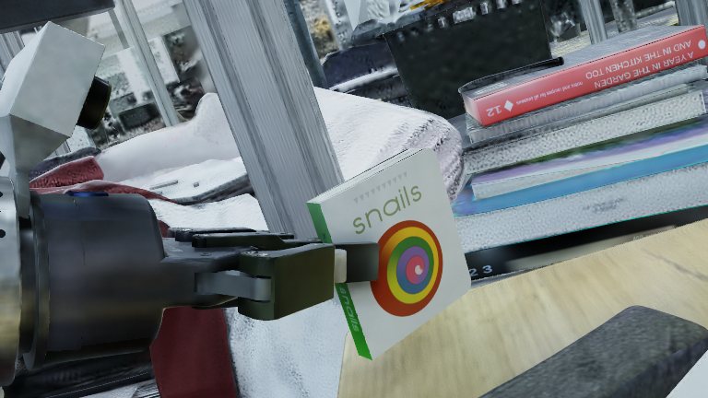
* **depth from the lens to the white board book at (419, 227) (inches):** 15.3
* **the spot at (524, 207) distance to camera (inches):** 23.1
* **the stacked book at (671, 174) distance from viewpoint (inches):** 21.1
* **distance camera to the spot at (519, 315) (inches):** 17.2
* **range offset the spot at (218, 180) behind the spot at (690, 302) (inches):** 16.6
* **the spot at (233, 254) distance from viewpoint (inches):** 11.6
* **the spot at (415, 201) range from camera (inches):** 15.2
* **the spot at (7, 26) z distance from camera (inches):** 17.2
